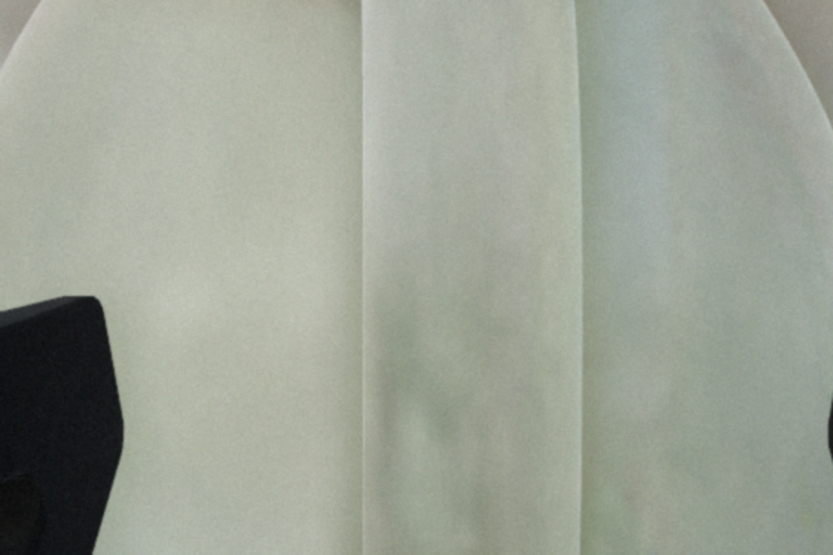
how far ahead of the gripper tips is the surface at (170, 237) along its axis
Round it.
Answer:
4 cm
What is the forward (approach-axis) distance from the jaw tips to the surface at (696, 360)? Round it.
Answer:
4 cm
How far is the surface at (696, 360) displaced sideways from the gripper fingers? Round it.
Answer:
right by 3 cm
